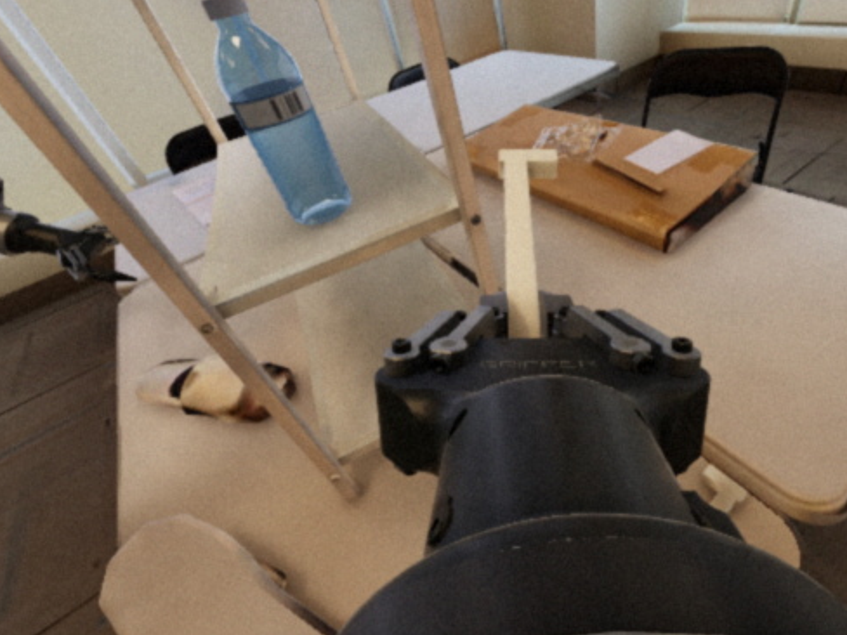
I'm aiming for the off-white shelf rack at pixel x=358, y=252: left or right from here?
left
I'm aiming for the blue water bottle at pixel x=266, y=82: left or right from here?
left
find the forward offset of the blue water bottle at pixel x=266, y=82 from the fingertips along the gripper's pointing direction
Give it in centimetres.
13.9
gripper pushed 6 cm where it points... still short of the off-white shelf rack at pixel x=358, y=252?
yes
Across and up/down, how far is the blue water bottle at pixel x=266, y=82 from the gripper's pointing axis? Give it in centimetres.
19.8 left and 13.1 up
